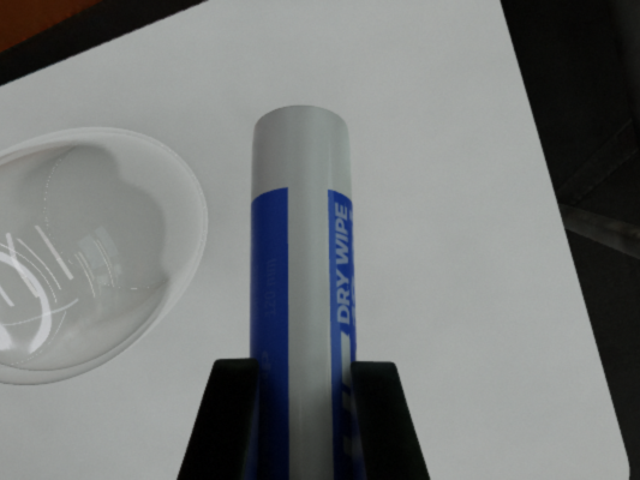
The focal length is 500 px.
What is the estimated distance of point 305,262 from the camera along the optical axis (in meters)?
0.08

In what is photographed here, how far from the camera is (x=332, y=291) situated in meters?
0.08

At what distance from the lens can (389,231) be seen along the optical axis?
258 millimetres

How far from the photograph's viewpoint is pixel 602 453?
302 mm

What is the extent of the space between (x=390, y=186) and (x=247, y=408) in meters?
0.20

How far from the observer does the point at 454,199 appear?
0.26m

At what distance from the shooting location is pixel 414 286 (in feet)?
0.88

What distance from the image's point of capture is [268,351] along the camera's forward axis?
0.07m

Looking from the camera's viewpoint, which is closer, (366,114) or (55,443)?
(366,114)

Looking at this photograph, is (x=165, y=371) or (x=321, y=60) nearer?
(x=321, y=60)

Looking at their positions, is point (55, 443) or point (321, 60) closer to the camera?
point (321, 60)

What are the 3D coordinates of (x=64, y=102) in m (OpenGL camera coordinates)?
(-0.120, 0.065, -0.233)

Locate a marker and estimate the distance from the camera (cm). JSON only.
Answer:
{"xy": [317, 185], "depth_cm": 8.3}

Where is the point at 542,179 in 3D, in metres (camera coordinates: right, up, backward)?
(0.111, 0.030, -0.255)

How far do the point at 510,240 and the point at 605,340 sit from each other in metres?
0.88

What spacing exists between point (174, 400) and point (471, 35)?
0.794 feet

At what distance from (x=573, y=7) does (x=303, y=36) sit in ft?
2.55

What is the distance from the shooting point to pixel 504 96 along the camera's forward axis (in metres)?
0.24

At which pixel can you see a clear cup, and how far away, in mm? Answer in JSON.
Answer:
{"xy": [4, 239], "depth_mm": 132}
